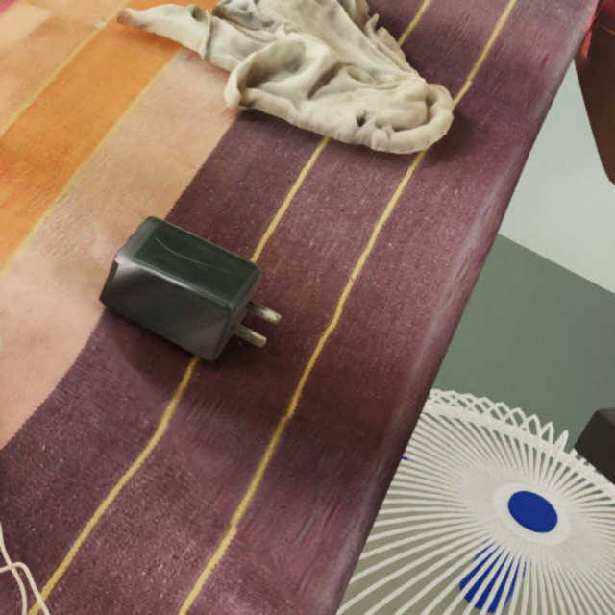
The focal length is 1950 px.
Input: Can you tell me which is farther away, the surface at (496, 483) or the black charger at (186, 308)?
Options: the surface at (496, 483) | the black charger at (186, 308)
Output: the surface at (496, 483)
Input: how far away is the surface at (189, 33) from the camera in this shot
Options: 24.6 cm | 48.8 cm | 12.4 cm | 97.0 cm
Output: 97.0 cm
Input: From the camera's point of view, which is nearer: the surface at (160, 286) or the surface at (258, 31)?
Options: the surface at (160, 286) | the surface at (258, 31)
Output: the surface at (160, 286)
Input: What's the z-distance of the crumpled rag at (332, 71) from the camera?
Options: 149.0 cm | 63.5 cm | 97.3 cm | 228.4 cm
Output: 97.3 cm
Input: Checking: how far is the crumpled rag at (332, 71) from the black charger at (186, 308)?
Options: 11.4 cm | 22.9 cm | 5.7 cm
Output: 22.9 cm
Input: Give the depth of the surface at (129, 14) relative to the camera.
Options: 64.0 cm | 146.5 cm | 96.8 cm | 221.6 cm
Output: 96.8 cm
